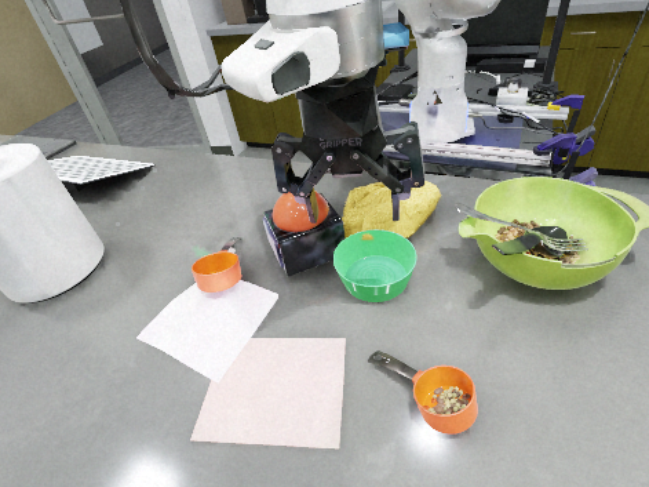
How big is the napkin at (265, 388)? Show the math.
Real size ≈ 16.7 cm
Edge pixels: (209, 386), (342, 393)
Size in the image = √((342 − 209)² + (393 − 386)²) = 133 px
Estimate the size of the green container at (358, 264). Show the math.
Real size ≈ 11.7 cm
Edge pixels: (335, 265), (414, 265)
Size in the image = 414 − 335 = 79 px
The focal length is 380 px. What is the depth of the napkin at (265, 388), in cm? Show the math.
Depth = focal length × real size / size in the image = 380 × 16.7 / 133 = 47.7 cm
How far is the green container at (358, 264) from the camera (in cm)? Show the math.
Depth = focal length × real size / size in the image = 380 × 11.7 / 79 = 56.3 cm
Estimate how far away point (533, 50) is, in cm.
135.6
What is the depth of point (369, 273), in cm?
58.1
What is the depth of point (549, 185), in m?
0.572
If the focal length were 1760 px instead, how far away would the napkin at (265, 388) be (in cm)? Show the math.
Depth = focal length × real size / size in the image = 1760 × 16.7 / 133 = 221.0 cm
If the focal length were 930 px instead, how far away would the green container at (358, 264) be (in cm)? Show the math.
Depth = focal length × real size / size in the image = 930 × 11.7 / 79 = 137.7 cm
